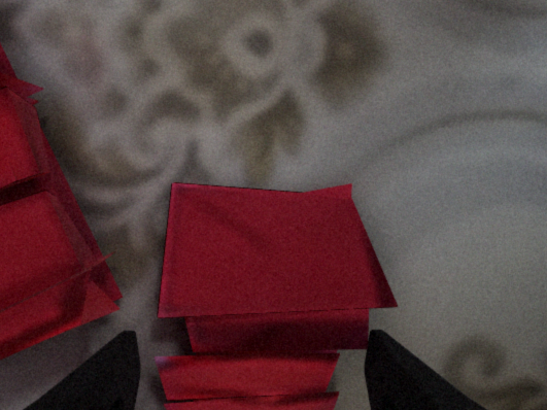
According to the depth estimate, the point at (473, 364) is thirteen centimetres from the camera.
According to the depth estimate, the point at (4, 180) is ten centimetres from the camera.
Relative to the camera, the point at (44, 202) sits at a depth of ten centimetres.
